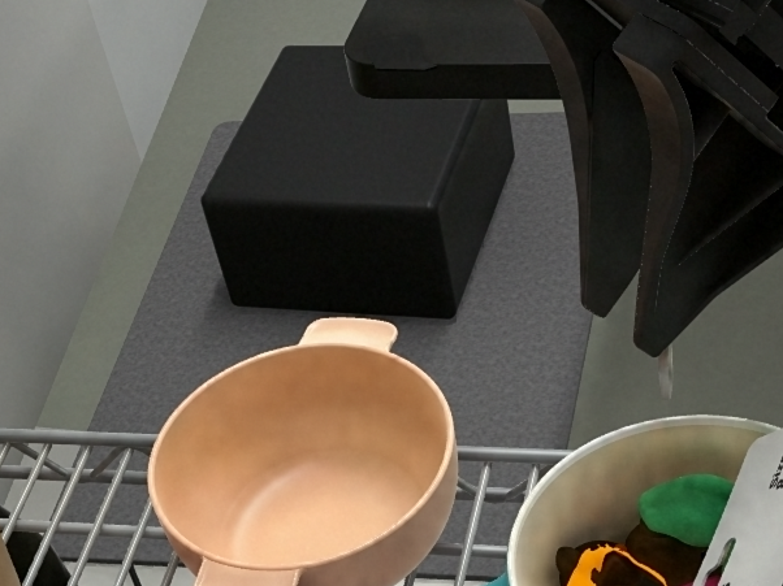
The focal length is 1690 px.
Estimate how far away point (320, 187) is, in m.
1.806
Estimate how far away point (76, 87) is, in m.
2.004
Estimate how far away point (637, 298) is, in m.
0.546
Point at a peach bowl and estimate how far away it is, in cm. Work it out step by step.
Position in the image: (341, 474)
Edges: (175, 552), (447, 405)
Size in the image = √((447 - 175)² + (552 - 405)²) = 309 px
Physical size ≈ 12.1 cm
Distance from the camera = focal length × physical size / size in the image = 1690 × 12.1 / 309 = 66.2 cm
